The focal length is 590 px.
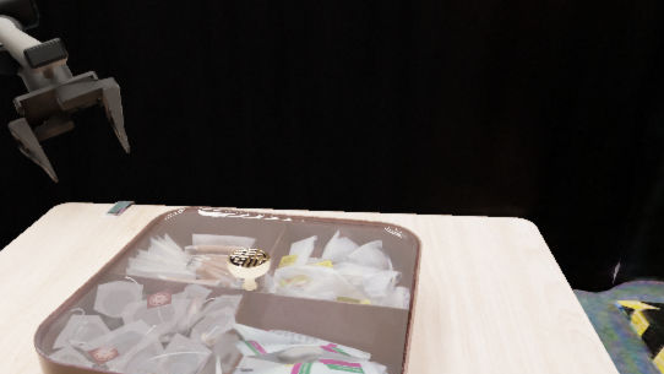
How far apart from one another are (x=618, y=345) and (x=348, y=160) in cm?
86.6

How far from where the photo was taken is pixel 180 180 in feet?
5.882

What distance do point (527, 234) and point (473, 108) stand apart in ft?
3.393

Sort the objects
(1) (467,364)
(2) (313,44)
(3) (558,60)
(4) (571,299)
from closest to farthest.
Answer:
1. (1) (467,364)
2. (4) (571,299)
3. (3) (558,60)
4. (2) (313,44)

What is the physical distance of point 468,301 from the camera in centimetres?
55.3

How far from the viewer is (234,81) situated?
67.18 inches

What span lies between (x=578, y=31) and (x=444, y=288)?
3.993ft

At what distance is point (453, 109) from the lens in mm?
1713

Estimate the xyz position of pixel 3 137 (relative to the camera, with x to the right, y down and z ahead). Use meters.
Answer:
(-1.026, -0.154, 1.753)

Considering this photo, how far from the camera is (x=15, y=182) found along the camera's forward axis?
5.905 feet

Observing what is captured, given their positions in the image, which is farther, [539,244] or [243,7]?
[243,7]

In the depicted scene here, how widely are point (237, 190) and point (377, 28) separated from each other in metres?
0.630

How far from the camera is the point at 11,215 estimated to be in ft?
6.025

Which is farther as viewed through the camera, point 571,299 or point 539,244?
point 539,244

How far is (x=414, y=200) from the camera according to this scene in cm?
181.5

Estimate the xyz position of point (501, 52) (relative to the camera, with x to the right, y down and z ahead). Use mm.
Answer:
(441, -352, 1631)

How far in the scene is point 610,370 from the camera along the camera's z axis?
46.6 centimetres
